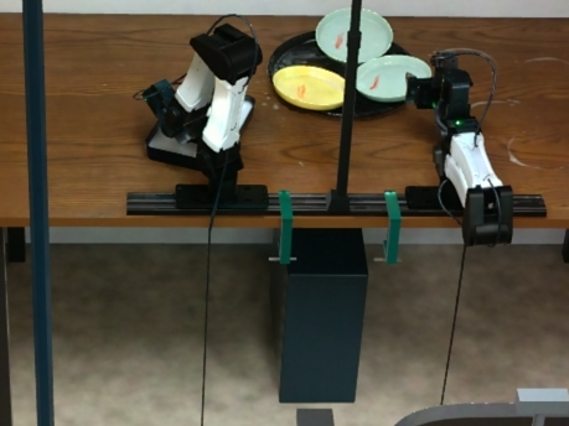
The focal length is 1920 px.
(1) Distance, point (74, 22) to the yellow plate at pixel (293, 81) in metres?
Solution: About 0.58 metres, straight-line.
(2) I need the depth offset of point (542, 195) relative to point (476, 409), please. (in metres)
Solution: by 1.04 metres
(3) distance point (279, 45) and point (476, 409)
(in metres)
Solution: 1.68 metres or so.
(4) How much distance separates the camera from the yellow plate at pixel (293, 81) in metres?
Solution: About 4.51 metres from the camera.
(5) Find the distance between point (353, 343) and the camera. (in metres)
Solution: The camera is 4.63 metres from point (353, 343).
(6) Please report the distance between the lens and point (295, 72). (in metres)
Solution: It's about 4.53 metres away.
